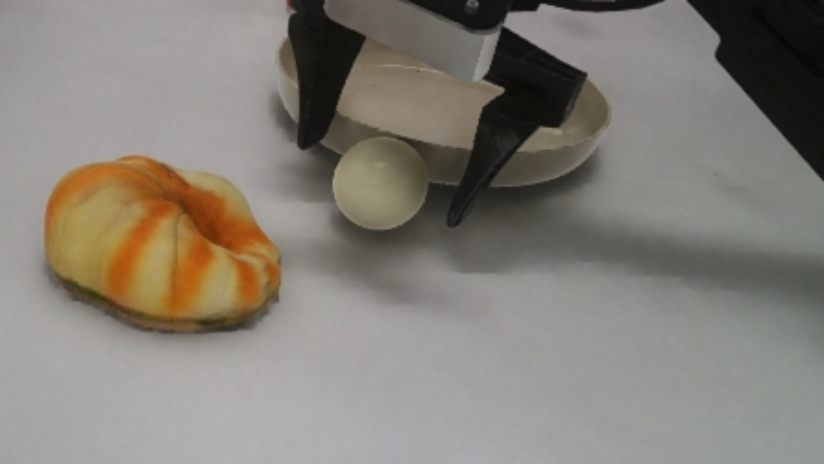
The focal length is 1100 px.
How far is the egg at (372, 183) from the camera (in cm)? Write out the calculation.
Real span: about 4.8 cm
Endpoints: (333, 183), (428, 183)
Span in the image = 428 - 333 = 95 px
Distance = focal length * real span / span in the image = 1100 * 4.8 / 95 = 55.6 cm
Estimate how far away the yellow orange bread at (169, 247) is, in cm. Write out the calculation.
Real span: about 10.8 cm
Endpoints: (44, 213), (280, 277)
Span in the image = sqrt((280 - 44)^2 + (277 - 213)^2) = 245 px
Distance = focal length * real span / span in the image = 1100 * 10.8 / 245 = 48.5 cm
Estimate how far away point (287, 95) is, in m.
0.645
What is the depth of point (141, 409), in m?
0.423
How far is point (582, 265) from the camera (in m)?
0.565
